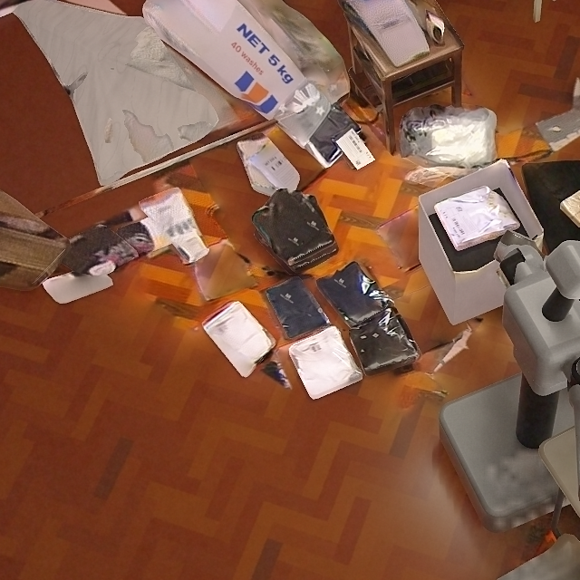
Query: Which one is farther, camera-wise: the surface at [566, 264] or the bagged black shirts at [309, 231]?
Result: the bagged black shirts at [309, 231]
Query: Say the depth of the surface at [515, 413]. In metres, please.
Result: approx. 4.18 meters
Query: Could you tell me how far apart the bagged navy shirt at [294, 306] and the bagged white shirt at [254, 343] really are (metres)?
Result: approx. 0.23 meters
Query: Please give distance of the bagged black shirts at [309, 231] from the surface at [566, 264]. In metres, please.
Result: approx. 1.89 meters
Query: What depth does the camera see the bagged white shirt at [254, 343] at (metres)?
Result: approx. 4.73 meters
